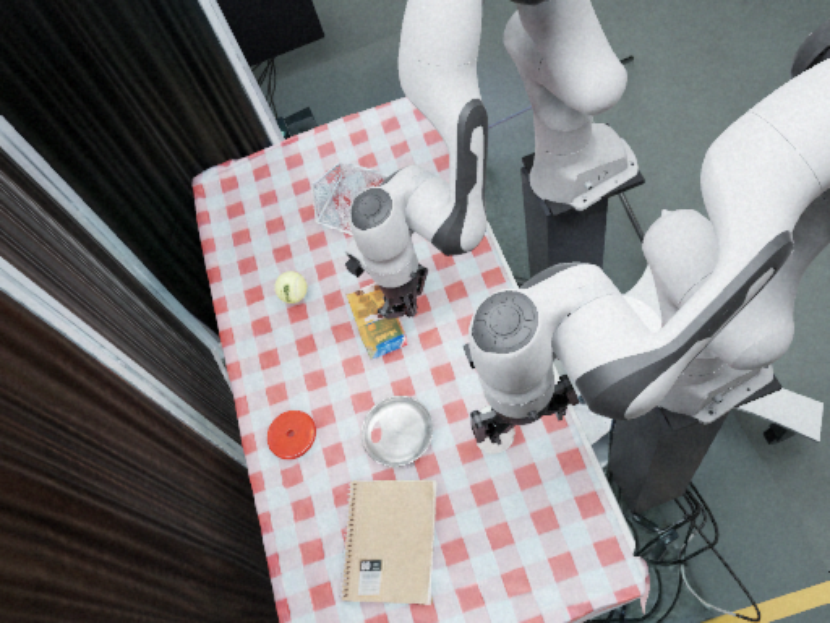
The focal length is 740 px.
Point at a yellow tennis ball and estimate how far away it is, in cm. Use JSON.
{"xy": [295, 286], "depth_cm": 150.3}
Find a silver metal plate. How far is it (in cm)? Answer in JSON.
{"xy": [396, 424], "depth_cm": 138.5}
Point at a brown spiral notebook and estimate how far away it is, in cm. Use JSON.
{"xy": [402, 526], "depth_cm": 128.4}
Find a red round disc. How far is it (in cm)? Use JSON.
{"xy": [282, 446], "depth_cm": 139.4}
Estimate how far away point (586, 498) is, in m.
1.260
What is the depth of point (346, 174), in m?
1.689
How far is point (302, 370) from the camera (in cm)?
147.5
